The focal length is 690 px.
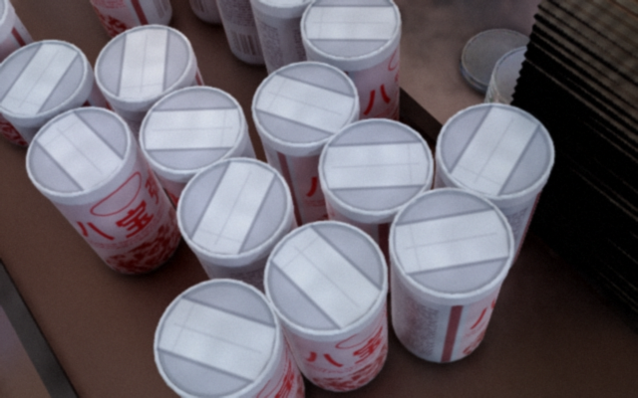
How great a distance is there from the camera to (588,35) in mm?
329

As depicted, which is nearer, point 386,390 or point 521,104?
point 521,104

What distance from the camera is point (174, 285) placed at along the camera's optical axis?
502 millimetres

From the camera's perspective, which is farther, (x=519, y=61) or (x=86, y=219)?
(x=519, y=61)

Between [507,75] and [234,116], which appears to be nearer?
[234,116]

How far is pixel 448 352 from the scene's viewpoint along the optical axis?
1.425ft

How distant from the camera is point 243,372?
343 millimetres

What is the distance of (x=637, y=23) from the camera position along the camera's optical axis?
30.2cm

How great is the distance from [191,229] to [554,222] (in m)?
0.241

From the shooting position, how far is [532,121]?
0.400m

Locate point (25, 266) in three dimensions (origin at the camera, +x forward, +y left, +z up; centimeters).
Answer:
(52.2, 22.2, -5.1)

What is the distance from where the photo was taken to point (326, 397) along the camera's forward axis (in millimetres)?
452

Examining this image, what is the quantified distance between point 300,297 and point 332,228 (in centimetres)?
4.3

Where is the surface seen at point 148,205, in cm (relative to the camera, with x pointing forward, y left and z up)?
(45.5, 11.3, -0.4)

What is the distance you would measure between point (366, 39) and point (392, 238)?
144mm

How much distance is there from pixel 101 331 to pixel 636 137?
36.7cm

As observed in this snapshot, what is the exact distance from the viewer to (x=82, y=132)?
428 mm
